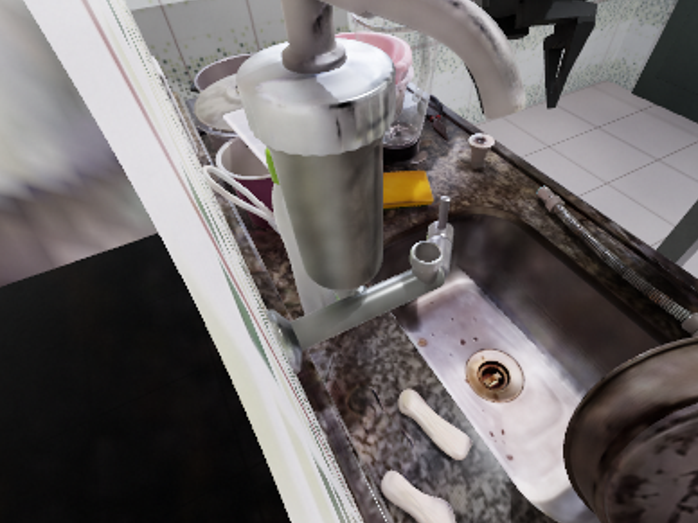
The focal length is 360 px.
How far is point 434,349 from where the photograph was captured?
1.947 feet

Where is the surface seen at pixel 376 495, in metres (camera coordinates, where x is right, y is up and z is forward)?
(0.024, -0.181, 0.262)

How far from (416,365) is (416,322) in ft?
0.721

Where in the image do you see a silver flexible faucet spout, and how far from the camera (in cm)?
(632, 277), 44.8 cm

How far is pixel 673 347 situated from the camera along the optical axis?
0.760 feet

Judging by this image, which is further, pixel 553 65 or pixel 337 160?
pixel 553 65

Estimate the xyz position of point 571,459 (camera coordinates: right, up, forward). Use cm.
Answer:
(18.8, -16.7, 27.3)

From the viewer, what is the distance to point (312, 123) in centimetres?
15.0

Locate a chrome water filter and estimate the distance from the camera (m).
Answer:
(322,146), 0.157 m

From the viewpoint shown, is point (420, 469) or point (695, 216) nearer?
point (420, 469)

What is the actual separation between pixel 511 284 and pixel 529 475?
31.3 cm

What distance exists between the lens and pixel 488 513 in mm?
307

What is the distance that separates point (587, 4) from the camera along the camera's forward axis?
344 millimetres

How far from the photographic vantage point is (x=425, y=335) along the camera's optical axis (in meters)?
0.614

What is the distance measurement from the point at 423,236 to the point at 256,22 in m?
1.483

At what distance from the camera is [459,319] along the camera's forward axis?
62.9 cm

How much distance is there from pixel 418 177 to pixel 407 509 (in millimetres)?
493

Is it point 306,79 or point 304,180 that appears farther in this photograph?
point 304,180

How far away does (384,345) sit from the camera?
43.9 cm
